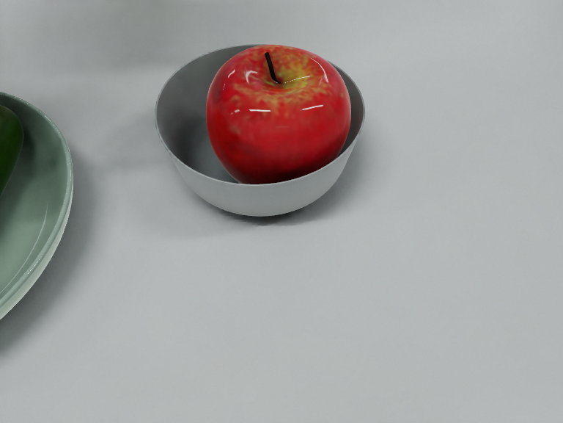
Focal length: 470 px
In the actual world, point (x=387, y=330) is how far from point (x=234, y=127)? In centimetres, please. A rough figure will do. Number only. -> 13
In the actual world, point (x=199, y=417) is how far from point (x=43, y=117)? In centimetres, please. A rough figure will do. Number only. -> 20
In the actual world, point (x=215, y=43) is how far from point (x=94, y=100)? In centimetres, please. A rough figure will do. Number only. -> 11
depth of point (x=199, y=417)
In centimetres, please. A rough figure will do. Number only. -> 21
Is point (x=234, y=127) nearer to the point the photo was taken from than point (x=215, y=43)? -> yep
Need the closer of point (x=43, y=117) and point (x=387, y=330) to the camera. -> point (x=387, y=330)
Say the depth of point (x=94, y=100). In centimetres, please. A rough figure will do. Number only. -> 34
